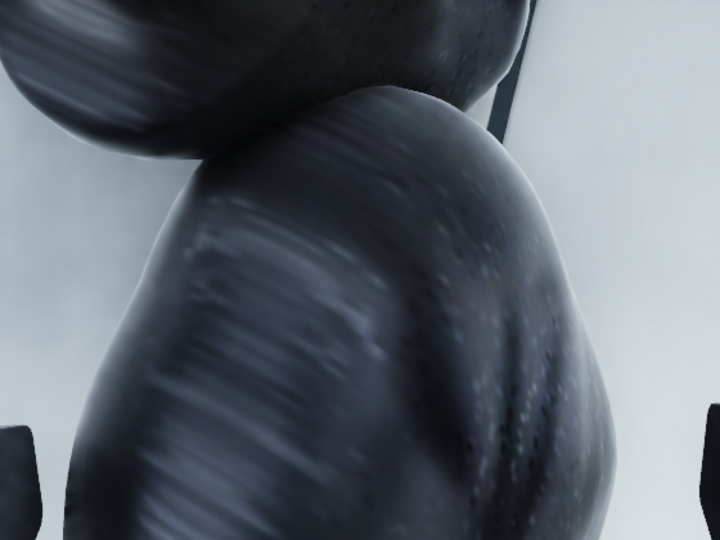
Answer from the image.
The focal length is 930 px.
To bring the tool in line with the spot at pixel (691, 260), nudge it right.
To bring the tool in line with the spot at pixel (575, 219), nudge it right.
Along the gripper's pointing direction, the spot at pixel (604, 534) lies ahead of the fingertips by 0.05m.
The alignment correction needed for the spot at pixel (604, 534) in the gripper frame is 0.04m to the right and 0.04m down.
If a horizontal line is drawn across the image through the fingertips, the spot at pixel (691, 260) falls above it.
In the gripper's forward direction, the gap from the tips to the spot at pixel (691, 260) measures 0.07m.
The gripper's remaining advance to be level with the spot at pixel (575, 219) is 0.07m.
